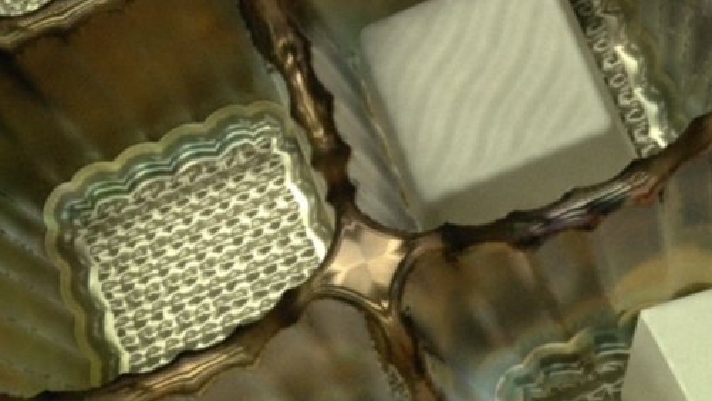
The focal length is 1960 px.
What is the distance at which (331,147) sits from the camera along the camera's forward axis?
0.658 feet

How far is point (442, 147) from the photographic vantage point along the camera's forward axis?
0.222m

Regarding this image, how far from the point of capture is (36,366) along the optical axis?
21.7 centimetres

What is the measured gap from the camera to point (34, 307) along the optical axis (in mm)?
225

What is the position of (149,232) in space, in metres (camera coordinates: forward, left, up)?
(0.241, 0.025, -0.004)

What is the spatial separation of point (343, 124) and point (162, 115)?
3.8 centimetres

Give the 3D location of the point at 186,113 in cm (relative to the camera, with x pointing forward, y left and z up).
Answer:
(23.8, 2.1, 1.1)

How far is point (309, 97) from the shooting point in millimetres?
203

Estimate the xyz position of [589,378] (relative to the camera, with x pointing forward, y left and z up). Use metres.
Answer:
(0.227, -0.027, -0.021)

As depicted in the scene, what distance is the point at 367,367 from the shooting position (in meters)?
0.206

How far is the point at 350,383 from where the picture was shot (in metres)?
0.211

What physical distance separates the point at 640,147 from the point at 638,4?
0.056 feet

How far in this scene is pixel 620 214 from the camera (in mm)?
196

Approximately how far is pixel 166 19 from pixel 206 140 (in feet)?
0.093

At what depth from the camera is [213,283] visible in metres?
0.238
